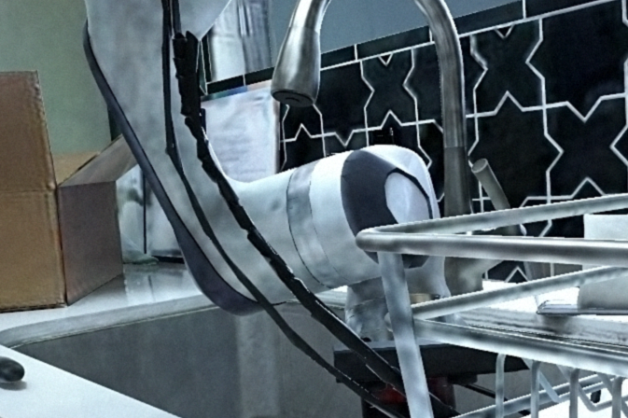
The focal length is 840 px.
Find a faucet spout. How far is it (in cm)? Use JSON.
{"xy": [302, 32], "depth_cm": 80.3}
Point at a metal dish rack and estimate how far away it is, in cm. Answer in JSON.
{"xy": [398, 240], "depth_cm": 36.3}
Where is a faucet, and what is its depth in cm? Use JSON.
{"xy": [458, 194], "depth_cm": 96.2}
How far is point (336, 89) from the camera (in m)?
1.259
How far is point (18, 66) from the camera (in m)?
1.806
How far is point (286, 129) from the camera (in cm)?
137.9
